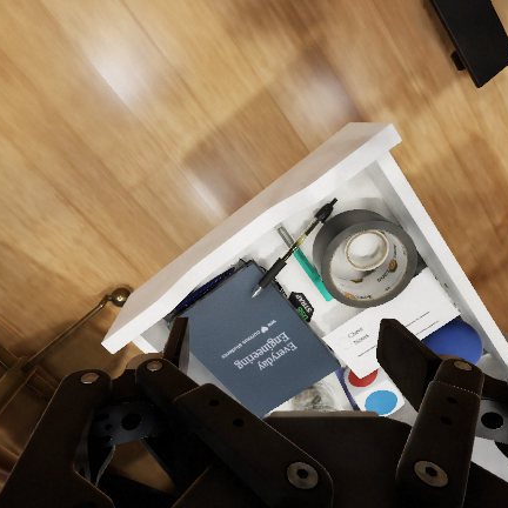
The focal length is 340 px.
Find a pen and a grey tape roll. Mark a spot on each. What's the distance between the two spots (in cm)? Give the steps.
Pen: pixel (278, 266), depth ≈ 37.3 cm
Grey tape roll: pixel (393, 286), depth ≈ 36.5 cm
Difference in the image plane ≈ 12.3 cm
Depth difference = 37.3 − 36.5 = 0.8 cm
Total distance = √(difference in the image plane² + depth difference²) = √(12.3² + 0.8²) = 12.3 cm
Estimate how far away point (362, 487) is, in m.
0.071
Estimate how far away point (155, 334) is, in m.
0.399
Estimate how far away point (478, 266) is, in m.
0.950
